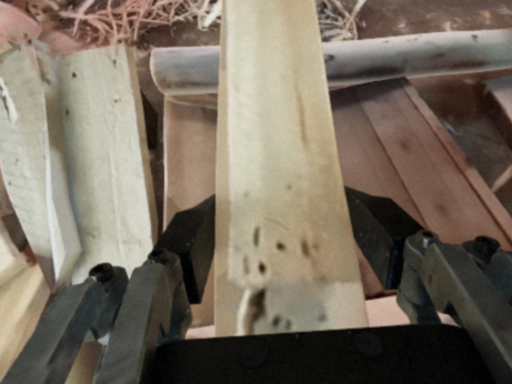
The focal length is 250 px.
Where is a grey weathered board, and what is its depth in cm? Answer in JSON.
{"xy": [7, 102], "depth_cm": 23.7}
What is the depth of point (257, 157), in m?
0.122
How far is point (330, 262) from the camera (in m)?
0.103
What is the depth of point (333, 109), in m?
0.268
